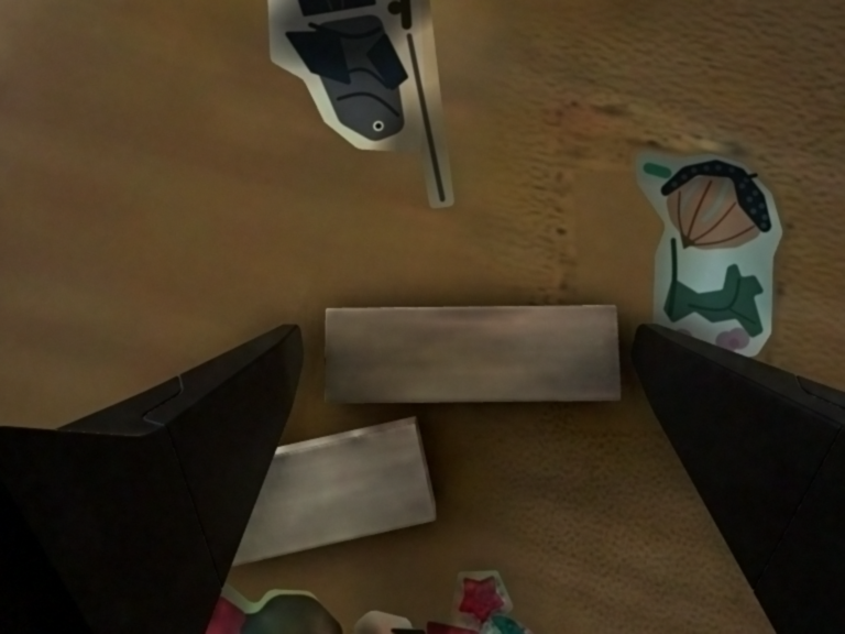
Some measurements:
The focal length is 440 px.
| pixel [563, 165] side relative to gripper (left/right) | Right. |
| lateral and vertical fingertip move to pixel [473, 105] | Right by 0.00 metres, up by 0.06 metres. |
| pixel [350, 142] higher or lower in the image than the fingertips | Higher. |
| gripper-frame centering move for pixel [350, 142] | Left by 0.03 metres, up by 0.04 metres. |
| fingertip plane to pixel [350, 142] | 0.04 metres. |
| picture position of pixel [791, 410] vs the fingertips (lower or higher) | Lower. |
